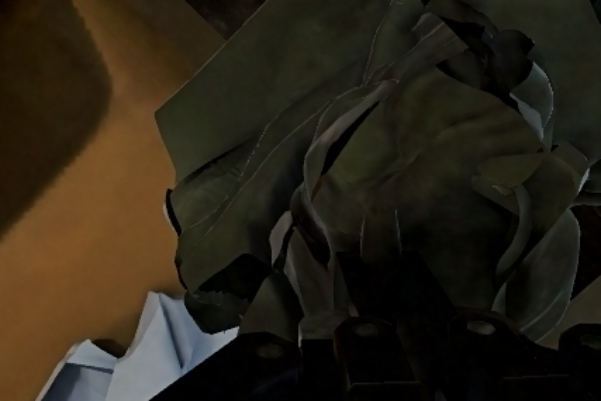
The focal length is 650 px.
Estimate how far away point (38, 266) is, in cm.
49.5
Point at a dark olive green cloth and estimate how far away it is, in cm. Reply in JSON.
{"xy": [458, 120], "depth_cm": 16.4}
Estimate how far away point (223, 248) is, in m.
0.216
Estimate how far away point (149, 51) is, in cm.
48.2
